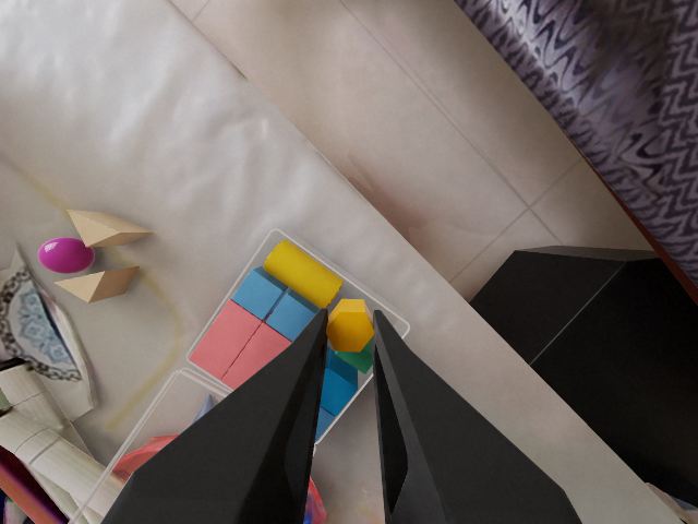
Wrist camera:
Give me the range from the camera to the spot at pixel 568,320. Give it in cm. I'd say 31.2 cm.
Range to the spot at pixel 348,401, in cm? Approximately 12.3 cm.
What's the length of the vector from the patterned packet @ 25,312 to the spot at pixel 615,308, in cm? It comes to 56.6 cm.
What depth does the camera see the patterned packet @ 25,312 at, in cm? 14.1 cm.
